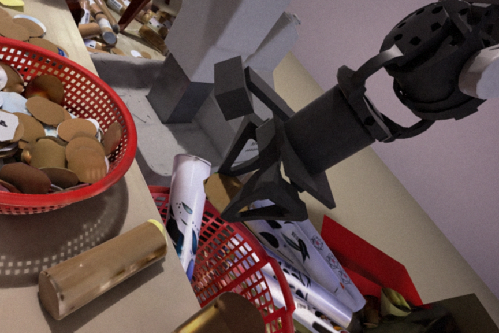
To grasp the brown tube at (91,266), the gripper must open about 55 millimeters.
